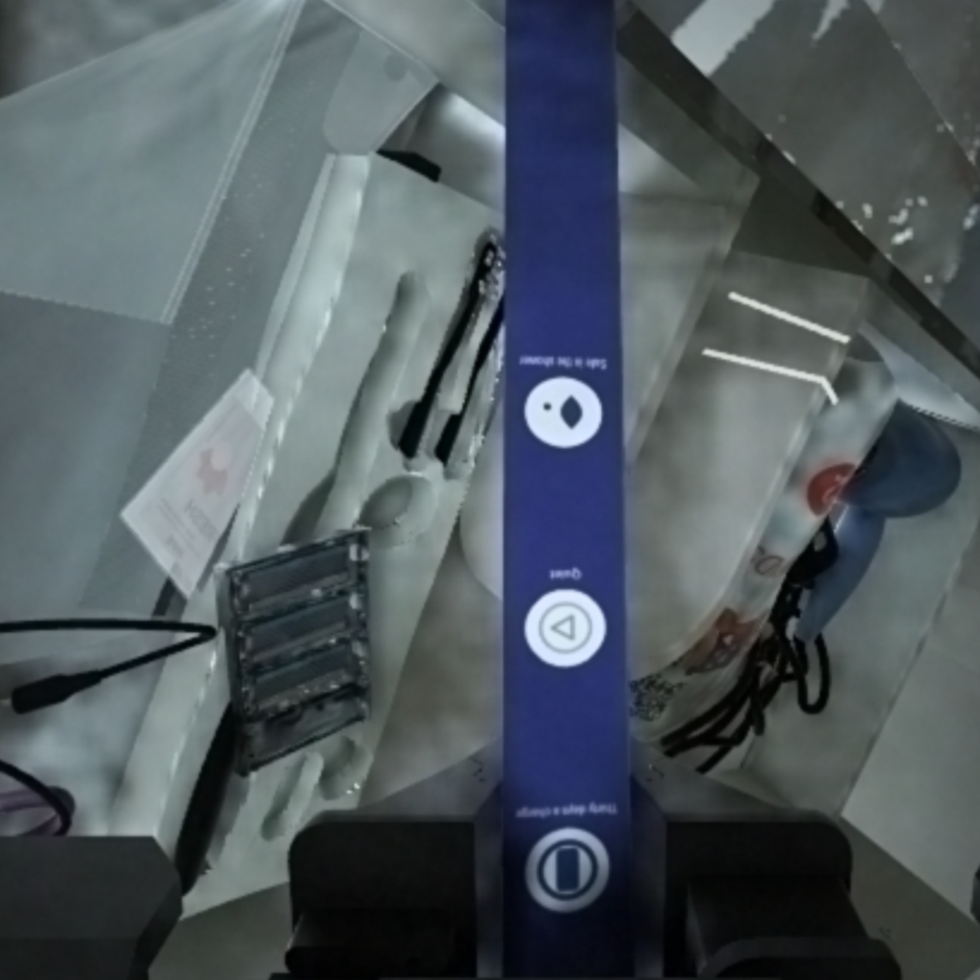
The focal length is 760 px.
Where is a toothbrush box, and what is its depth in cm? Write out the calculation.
Location: (554, 17)
Edge pixels: (503, 466), (625, 466)
Size in the image = 625 - 503 = 122 px
Physical size ≈ 2.4 cm
Distance from the camera = focal length · physical size / size in the image = 760 · 2.4 / 122 = 15.0 cm
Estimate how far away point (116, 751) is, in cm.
28.0
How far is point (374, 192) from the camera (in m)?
0.232
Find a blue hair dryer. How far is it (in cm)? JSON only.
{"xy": [911, 463], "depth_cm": 45.7}
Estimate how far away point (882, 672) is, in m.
0.570
